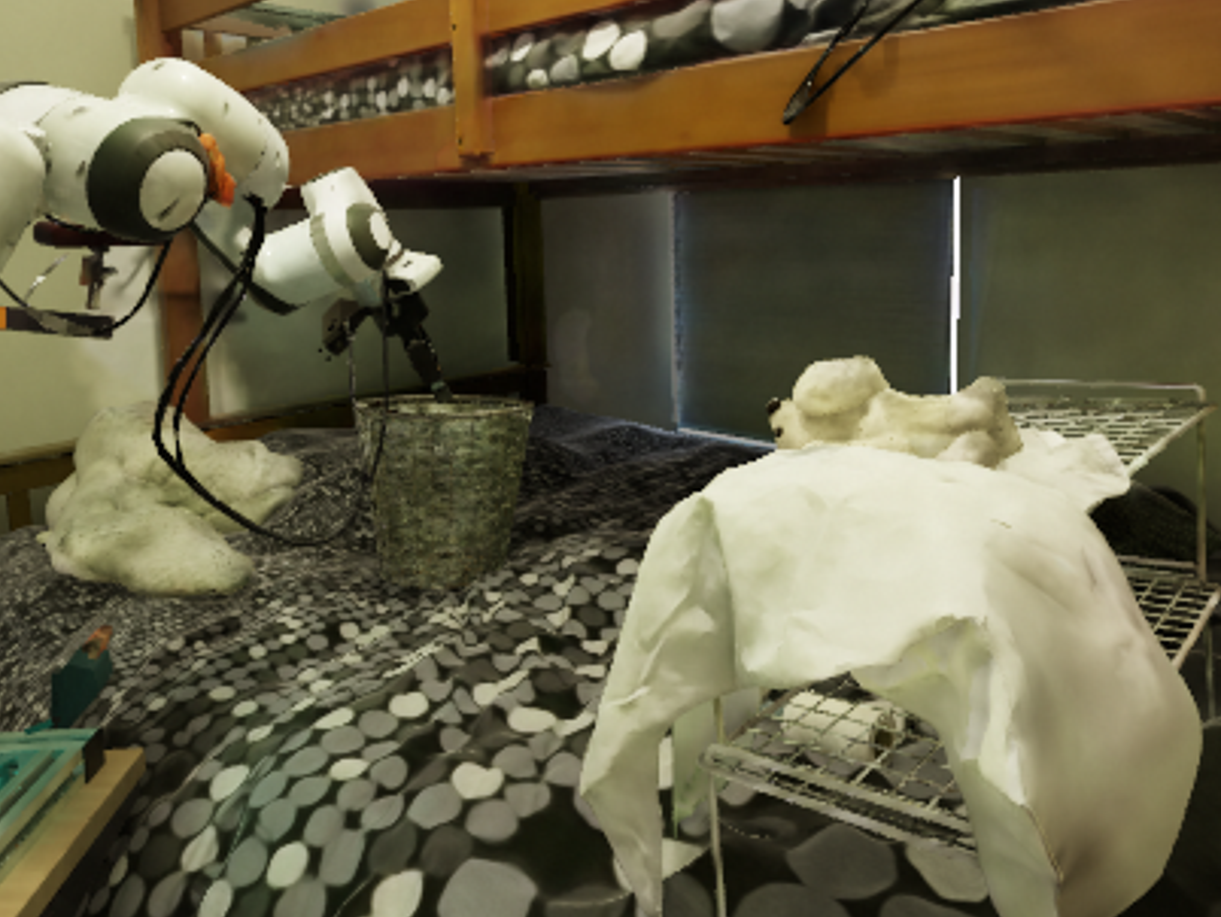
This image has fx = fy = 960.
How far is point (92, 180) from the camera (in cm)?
76.4
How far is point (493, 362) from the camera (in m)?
2.847
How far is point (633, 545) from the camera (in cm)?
157.6
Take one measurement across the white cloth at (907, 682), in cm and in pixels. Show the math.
Actual size ~ 34.9 cm
Edge pixels: (610, 670), (1190, 694)
Size in pixels = sqrt((1190 - 610)**2 + (694 - 670)**2) = 580 px
